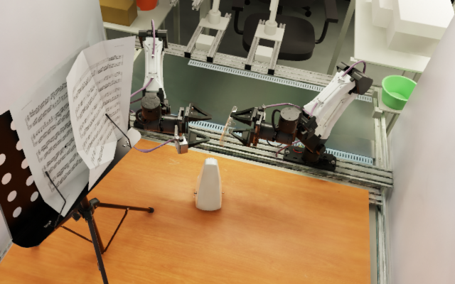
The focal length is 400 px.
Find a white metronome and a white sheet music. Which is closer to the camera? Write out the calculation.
White metronome: pixel (203, 201), depth ≈ 132.7 cm
White sheet music: pixel (92, 134), depth ≈ 83.1 cm
Depths: 83.1 < 132.7
Answer: white sheet music
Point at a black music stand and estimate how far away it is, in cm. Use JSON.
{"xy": [28, 221], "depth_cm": 76.3}
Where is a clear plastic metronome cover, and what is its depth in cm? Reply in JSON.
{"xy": [225, 133], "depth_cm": 122.2}
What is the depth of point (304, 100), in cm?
178.4
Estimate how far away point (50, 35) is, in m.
1.289
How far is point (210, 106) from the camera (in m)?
1.712
